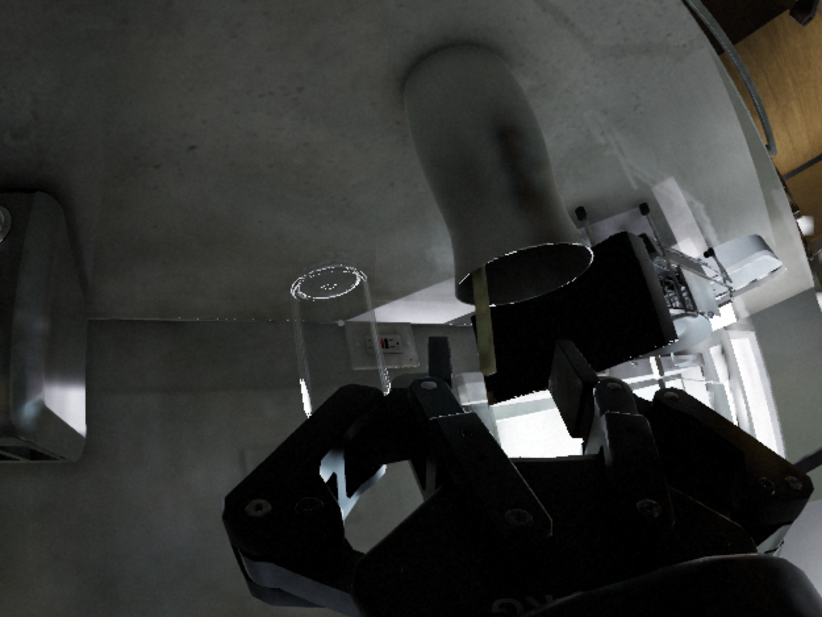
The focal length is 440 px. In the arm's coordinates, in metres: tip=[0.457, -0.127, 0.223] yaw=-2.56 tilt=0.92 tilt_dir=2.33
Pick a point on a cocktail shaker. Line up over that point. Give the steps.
Cocktail shaker: pixel (476, 163)
Where the gripper would land: (400, 31)
Offset right in the picture ≈ 0.023 m
Offset up in the picture ≈ -0.021 m
Picture right, in the arm's axes = (cos(yaw), sin(yaw)) = (cos(-2.56), sin(-2.56)) = (-0.836, -0.549)
Picture up, in the arm's axes = (-sin(yaw), cos(yaw)) = (0.549, -0.836)
Move = offset right × picture right + offset up × picture up = 0.023 × (-0.836, -0.549) + (-0.021) × (0.549, -0.836) = (-0.031, 0.005) m
New position = tip + move = (0.457, -0.127) + (-0.031, 0.005) = (0.426, -0.122) m
Distance to move = √((-0.031)² + 0.005²) = 0.031 m
Lined up already (within 0.02 m)? 0.031 ≥ 0.02, so no
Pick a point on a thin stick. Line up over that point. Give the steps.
Thin stick: pixel (485, 342)
Where the gripper would land: (400, 31)
Offset right in the picture ≈ 0.002 m
Offset up in the picture ≈ -0.019 m
Picture right, in the arm's axes = (cos(yaw), sin(yaw)) = (cos(-2.56), sin(-2.56)) = (-0.836, -0.549)
Picture up, in the arm's axes = (-sin(yaw), cos(yaw)) = (0.549, -0.836)
Move = offset right × picture right + offset up × picture up = 0.002 × (-0.836, -0.549) + (-0.019) × (0.549, -0.836) = (-0.012, 0.015) m
New position = tip + move = (0.457, -0.127) + (-0.012, 0.015) = (0.445, -0.112) m
Distance to move = √((-0.012)² + 0.015²) = 0.019 m
Lined up already (within 0.02 m)? 0.019 < 0.02, so yes
